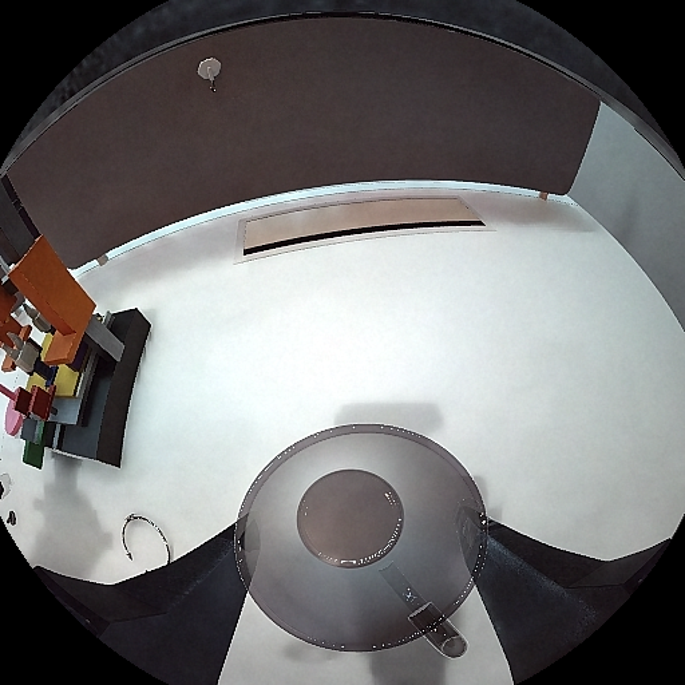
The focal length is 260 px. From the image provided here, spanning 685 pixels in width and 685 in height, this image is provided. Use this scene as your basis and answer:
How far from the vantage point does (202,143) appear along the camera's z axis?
0.265m

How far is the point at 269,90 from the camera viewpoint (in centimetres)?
22.8

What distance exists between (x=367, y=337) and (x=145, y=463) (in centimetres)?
23.8

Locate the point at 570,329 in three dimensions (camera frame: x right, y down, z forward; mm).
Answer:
(281, -16, 241)

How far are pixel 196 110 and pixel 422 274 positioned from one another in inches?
14.90

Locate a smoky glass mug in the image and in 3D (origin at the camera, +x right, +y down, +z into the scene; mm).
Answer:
(340, 529), at (-1, 108, 126)

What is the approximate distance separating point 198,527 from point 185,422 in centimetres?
9.2

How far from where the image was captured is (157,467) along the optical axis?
17.2cm

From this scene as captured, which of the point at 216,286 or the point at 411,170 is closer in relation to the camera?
the point at 216,286

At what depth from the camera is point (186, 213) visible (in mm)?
347

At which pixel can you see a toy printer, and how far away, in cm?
(106, 394), 17.2 cm

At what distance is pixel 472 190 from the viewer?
0.433 metres

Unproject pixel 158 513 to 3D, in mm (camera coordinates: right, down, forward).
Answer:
(-153, 142, 150)

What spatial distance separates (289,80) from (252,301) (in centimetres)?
30.8

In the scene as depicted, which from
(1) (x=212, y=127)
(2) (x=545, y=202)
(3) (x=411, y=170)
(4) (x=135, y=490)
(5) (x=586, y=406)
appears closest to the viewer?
(4) (x=135, y=490)

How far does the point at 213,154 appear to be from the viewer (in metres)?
0.284

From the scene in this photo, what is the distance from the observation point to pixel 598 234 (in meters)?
0.395

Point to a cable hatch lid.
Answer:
(260, 236)

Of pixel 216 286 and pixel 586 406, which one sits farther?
pixel 216 286

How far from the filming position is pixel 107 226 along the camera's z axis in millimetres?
299
